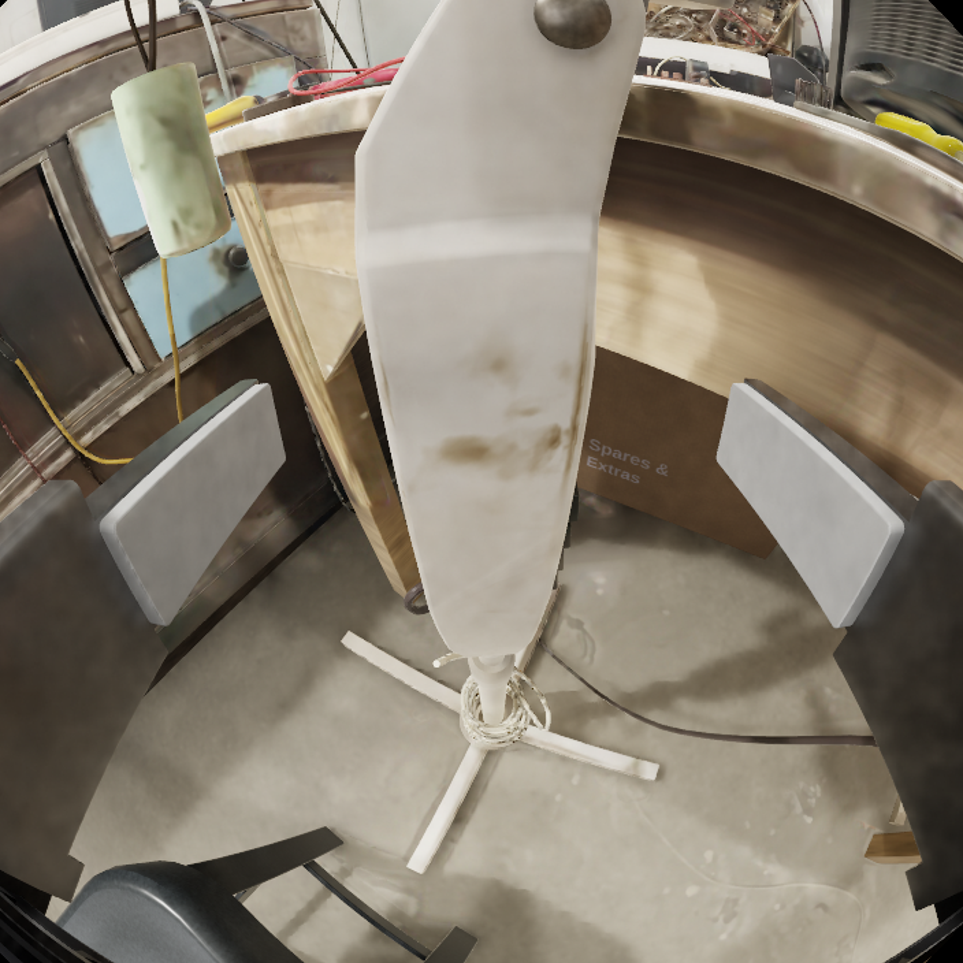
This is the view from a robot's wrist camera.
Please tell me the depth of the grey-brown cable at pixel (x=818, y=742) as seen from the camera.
18.0 cm

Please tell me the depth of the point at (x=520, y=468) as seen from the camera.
13.6 cm

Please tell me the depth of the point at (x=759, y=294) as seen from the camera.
14.1 cm

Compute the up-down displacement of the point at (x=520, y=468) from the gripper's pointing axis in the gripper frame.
down: 3.3 cm

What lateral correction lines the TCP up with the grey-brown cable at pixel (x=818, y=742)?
right: 19.7 cm

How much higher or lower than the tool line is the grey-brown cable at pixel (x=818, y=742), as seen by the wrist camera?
down: 19.0 cm

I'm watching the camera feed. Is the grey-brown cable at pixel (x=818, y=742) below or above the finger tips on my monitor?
below

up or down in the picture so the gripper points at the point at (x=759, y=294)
up

